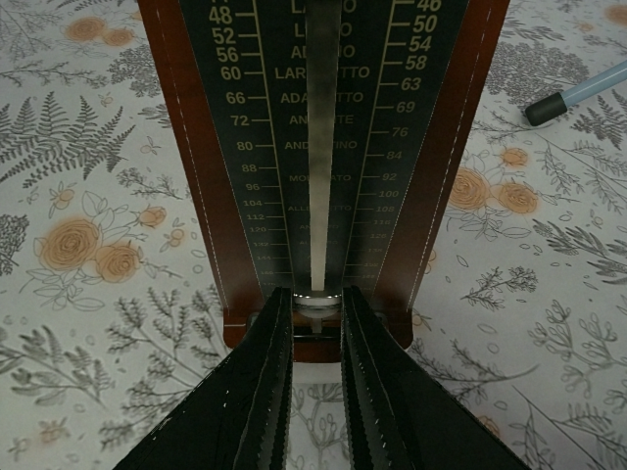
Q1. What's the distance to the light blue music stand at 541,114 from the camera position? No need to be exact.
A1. 24 cm

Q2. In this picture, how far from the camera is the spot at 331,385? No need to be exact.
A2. 18 cm

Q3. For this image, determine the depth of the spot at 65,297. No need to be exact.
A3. 20 cm

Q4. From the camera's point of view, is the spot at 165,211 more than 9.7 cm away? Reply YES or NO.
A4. YES

